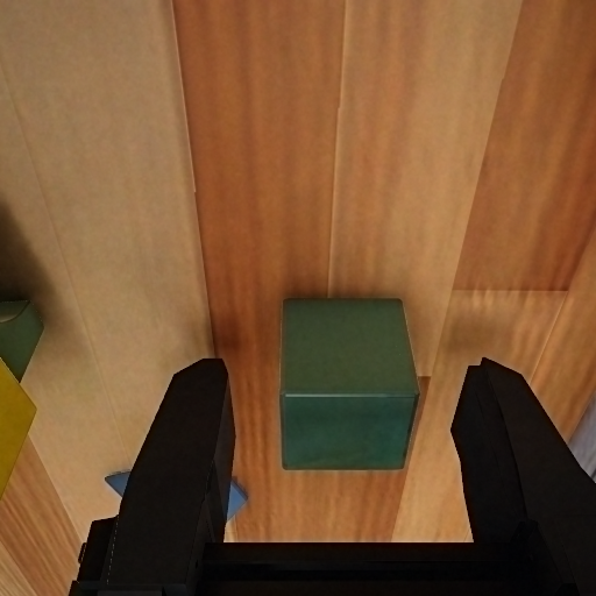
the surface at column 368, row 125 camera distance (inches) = 4.6
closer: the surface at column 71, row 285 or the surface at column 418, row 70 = surface at column 418, row 70
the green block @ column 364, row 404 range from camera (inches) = 4.9
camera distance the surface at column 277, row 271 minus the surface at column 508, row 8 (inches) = 1.5
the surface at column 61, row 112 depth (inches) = 4.5
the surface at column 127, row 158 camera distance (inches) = 4.7
